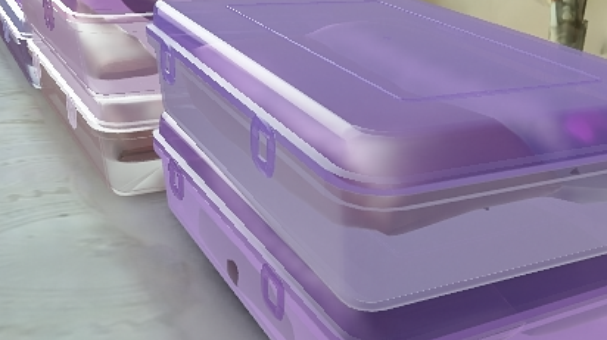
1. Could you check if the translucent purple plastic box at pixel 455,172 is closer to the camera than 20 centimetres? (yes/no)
yes
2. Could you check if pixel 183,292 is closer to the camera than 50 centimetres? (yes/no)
yes
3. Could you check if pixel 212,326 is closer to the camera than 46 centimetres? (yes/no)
yes
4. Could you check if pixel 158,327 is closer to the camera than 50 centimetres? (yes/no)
yes
